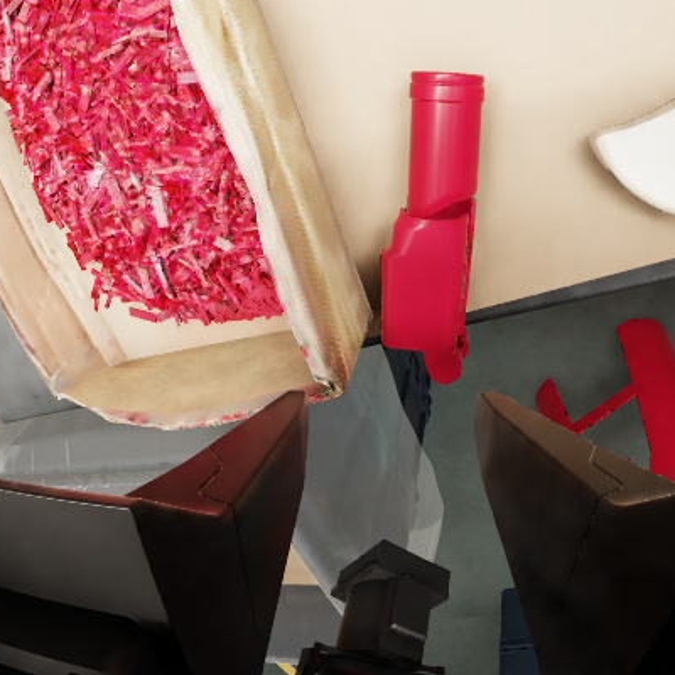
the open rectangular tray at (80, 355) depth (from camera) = 25.7 centimeters
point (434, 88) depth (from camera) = 15.0 centimeters
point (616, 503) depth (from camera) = 5.4 centimeters
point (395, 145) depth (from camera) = 18.7 centimeters
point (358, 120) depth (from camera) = 18.5 centimeters
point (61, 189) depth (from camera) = 22.5 centimeters
